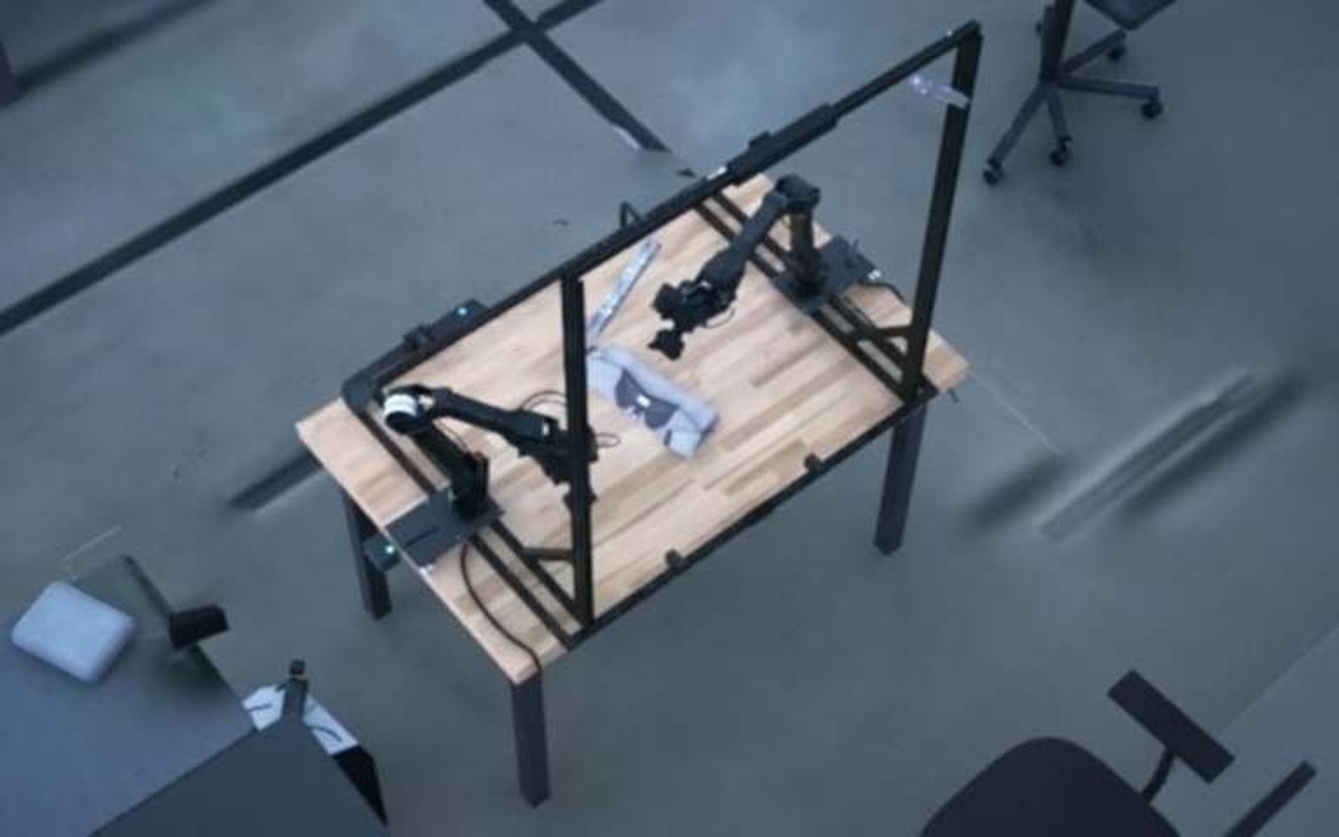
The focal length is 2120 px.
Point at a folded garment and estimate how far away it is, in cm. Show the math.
Location: (668, 403)
Edges: (632, 416), (660, 374)
Span in the image = sqrt((660 - 632)^2 + (416 - 374)^2) = 50 px
Physical span: about 10.7 cm
Distance from the camera = focal length * physical span / span in the image = 2120 * 10.7 / 50 = 453.7 cm
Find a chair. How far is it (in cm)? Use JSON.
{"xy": [1135, 9], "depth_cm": 554.9}
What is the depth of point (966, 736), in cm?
488.3
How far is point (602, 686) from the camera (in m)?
4.947
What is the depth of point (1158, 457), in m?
5.348
